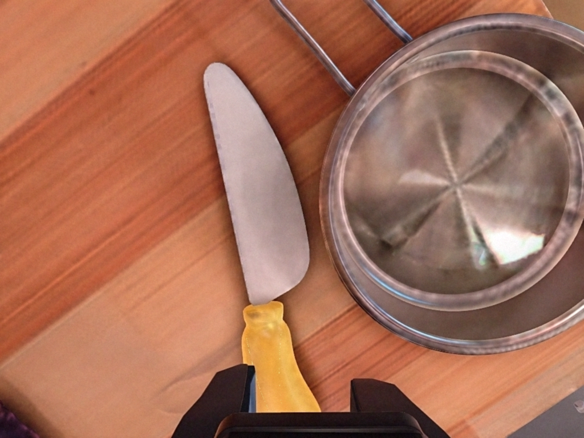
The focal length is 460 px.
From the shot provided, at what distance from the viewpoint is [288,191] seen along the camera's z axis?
0.15 meters

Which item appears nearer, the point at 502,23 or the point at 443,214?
the point at 502,23

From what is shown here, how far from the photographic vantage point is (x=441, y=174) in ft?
0.52

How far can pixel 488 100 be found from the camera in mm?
154

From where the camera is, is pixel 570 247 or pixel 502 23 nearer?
pixel 502 23

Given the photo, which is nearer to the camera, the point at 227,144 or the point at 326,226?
the point at 326,226

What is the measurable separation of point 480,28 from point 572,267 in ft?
0.27

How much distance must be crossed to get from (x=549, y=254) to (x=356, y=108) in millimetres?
90

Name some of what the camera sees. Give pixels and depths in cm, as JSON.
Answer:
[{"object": "silver metal pan", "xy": [412, 246], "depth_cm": 16.1}, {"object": "knife", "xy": [266, 193], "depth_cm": 15.4}]

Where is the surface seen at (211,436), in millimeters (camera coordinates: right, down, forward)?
(-16, 43, 92)

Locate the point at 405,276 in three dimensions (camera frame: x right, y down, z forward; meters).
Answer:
(0.040, 0.020, 0.163)

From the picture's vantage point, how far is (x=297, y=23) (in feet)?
0.41

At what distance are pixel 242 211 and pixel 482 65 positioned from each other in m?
0.09

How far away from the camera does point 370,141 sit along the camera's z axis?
156mm

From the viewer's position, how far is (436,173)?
0.16 metres

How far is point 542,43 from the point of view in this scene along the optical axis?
0.431 ft

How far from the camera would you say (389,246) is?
0.16 m
